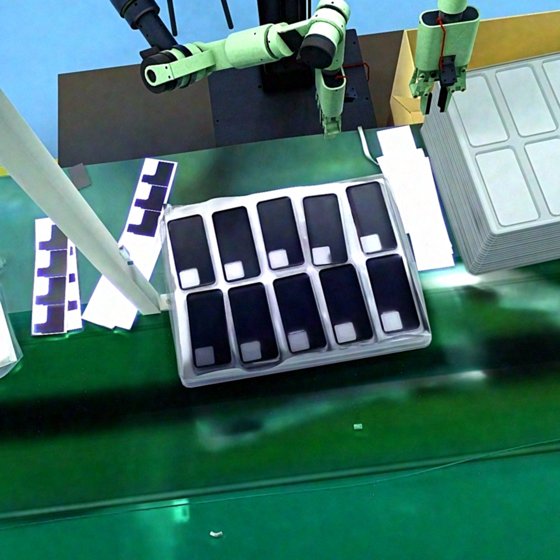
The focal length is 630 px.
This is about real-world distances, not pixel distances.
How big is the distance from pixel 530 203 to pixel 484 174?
10.4 cm

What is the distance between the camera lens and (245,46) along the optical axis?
1109 millimetres

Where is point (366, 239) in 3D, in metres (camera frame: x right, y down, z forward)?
(0.191, -0.090, 1.392)

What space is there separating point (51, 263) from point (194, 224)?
0.345m

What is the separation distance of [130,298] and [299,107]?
106.7 centimetres

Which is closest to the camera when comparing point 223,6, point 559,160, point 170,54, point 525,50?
point 170,54

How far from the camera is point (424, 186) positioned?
58.00 inches

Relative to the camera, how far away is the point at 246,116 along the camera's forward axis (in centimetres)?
208.6

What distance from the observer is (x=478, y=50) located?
6.269ft

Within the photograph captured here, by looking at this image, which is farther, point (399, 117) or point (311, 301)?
point (399, 117)

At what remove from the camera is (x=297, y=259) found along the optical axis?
4.512ft

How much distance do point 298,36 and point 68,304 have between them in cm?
77.8

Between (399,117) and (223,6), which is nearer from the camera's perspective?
(399,117)

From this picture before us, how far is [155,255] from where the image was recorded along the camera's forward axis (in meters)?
1.455

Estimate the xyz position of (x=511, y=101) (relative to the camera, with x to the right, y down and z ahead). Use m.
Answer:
(0.482, -0.372, 1.316)

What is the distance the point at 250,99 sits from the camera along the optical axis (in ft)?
6.912

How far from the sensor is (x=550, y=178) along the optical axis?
1254 mm

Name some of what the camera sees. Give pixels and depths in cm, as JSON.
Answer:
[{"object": "off-white post", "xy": [71, 213], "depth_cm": 91.5}, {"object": "white paper sheets", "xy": [428, 243], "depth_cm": 142.6}, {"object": "phone cases", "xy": [366, 218], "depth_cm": 140.8}, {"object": "sticker strips", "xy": [57, 284], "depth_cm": 143.8}, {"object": "black phone case", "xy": [191, 250], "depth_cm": 140.2}]
